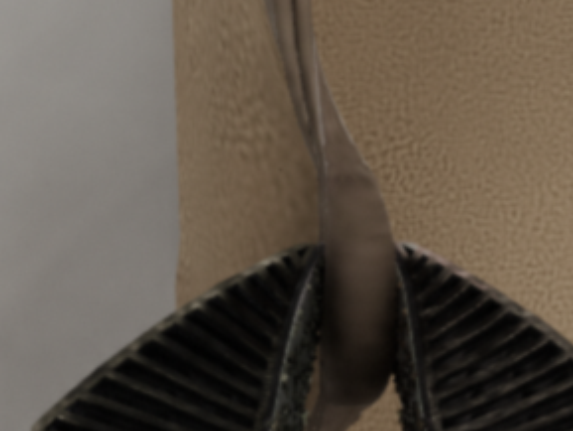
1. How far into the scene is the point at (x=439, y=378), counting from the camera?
12.6 centimeters.
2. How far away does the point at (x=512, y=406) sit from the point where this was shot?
12.1 centimeters.
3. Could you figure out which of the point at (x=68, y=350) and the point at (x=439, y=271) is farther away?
The point at (x=68, y=350).
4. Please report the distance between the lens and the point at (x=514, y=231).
33.4 centimeters.
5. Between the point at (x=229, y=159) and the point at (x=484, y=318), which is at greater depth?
The point at (x=229, y=159).
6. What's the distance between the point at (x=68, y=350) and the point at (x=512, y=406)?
22.4 centimeters.
